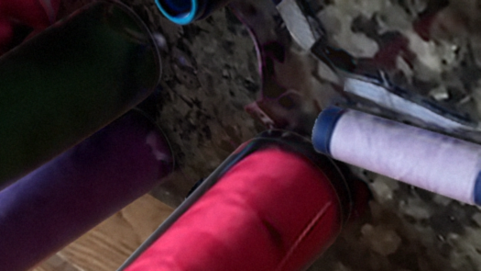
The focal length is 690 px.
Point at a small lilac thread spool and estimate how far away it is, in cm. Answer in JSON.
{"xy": [409, 156], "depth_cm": 19.7}
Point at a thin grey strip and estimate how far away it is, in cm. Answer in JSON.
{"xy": [378, 98], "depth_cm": 20.6}
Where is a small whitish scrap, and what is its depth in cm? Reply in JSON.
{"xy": [302, 28], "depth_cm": 21.3}
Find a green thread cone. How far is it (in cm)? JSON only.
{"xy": [11, 100], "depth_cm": 24.2}
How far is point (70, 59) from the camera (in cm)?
25.4
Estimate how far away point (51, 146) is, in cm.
25.5
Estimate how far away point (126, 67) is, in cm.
26.5
